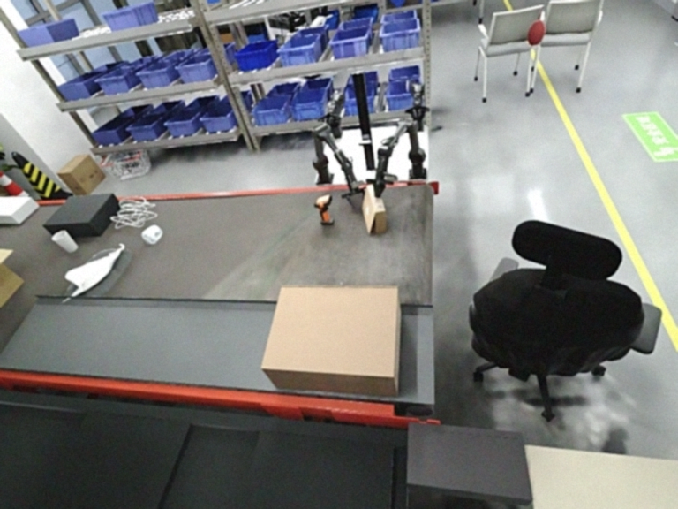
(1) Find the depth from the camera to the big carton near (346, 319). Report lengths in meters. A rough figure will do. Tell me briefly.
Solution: Close to 1.4m.
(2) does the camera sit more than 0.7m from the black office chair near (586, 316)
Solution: Yes
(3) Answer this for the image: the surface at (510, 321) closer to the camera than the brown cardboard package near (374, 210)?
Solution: Yes
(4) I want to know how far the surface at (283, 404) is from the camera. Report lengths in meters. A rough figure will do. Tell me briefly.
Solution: I'd say 1.4m.
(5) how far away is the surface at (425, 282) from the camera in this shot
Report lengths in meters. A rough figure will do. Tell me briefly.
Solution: The surface at (425, 282) sits about 1.7m away.
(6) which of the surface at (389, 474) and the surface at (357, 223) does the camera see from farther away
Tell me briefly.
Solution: I think the surface at (357, 223).
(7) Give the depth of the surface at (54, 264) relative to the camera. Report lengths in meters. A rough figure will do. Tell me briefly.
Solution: I'd say 2.3m.
